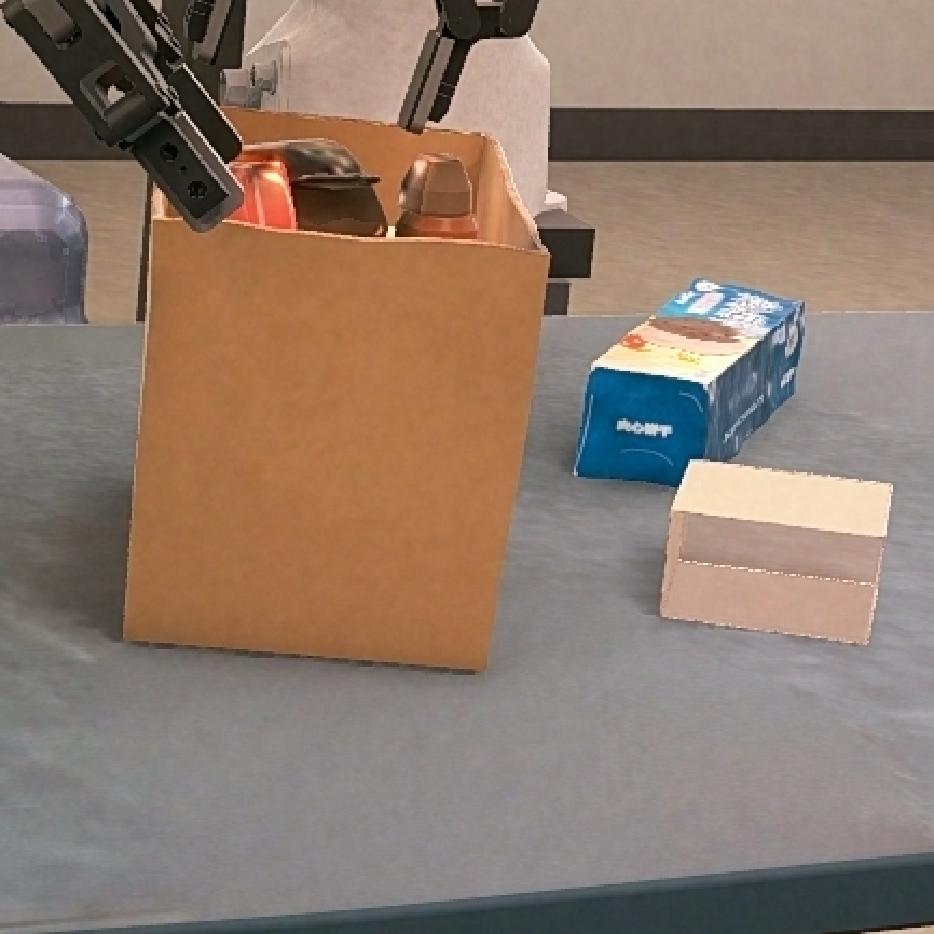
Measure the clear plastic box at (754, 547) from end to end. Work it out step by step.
Physical size ≈ 8.1 cm
Opposite edges: (668, 536), (881, 565)
Apparent size = √((881 - 668)² + (565 - 536)²) = 215 px
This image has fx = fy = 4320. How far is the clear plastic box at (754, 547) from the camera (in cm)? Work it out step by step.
Depth = focal length · physical size / apparent size = 4320 · 8.1 / 215 = 162.8 cm
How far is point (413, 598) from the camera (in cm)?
154.6
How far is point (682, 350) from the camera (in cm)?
186.9
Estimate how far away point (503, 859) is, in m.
1.37
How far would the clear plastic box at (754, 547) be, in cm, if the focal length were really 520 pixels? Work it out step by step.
Depth = focal length · physical size / apparent size = 520 · 8.1 / 215 = 19.6 cm
